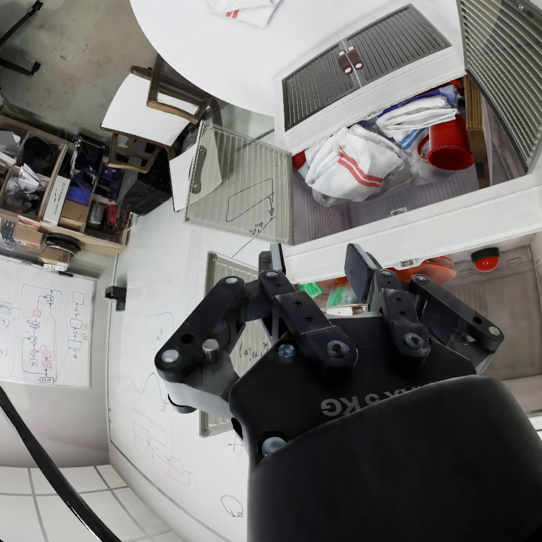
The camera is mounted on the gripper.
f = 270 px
Of the two, the white towel near (341,173) and the brown wooden block near (473,97), the one nearest the camera is the brown wooden block.
Of the two, the white folded cloth near (409,115) and the point at (273,448), the one nearest the camera is the point at (273,448).
Of the two, the point at (133,256) and the point at (448,276), the one nearest the camera is the point at (448,276).
Of the two, the point at (173,180) and the point at (500,154), the one nearest the camera is the point at (500,154).
Of the two, the toy red buzzer near (485,262) and the point at (398,204), the one nearest the camera is the toy red buzzer near (485,262).
